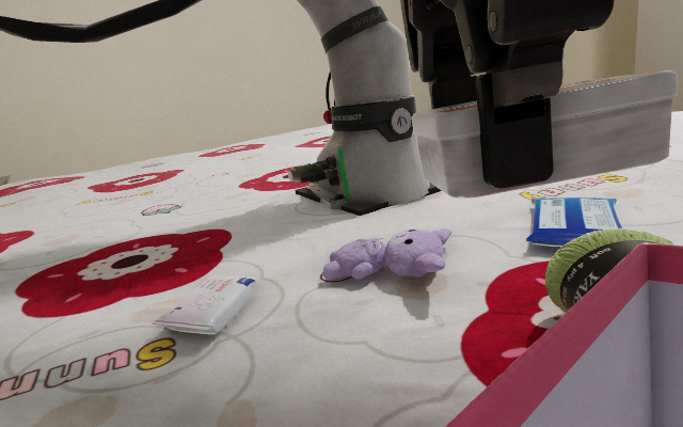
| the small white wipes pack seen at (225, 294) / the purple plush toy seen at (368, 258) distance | 12.8 cm |
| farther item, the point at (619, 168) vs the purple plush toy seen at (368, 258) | The purple plush toy seen at (368, 258) |
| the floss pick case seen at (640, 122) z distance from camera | 14.4 cm |
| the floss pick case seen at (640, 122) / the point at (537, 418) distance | 11.1 cm |
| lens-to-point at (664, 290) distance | 13.5 cm |
